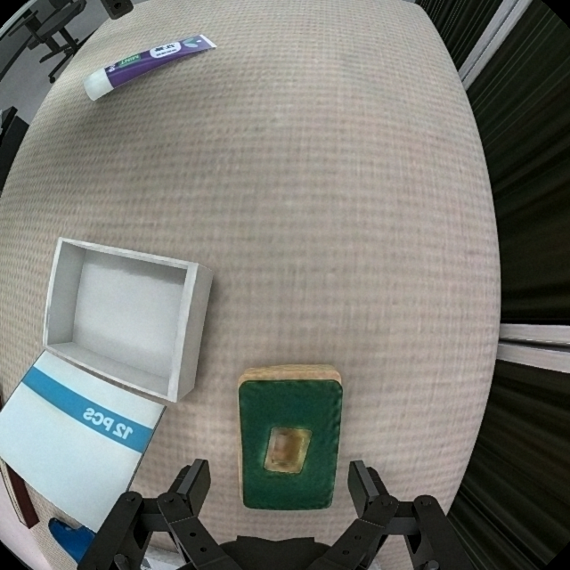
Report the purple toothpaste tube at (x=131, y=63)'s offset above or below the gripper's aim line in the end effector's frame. up by 365 mm
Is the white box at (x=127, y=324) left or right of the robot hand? left
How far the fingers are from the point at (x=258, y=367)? 73 mm
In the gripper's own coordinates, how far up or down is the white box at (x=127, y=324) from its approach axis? up by 85 mm
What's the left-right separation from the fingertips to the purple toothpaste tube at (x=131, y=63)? left by 169 mm
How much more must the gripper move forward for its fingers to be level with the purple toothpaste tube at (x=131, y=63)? 32 mm
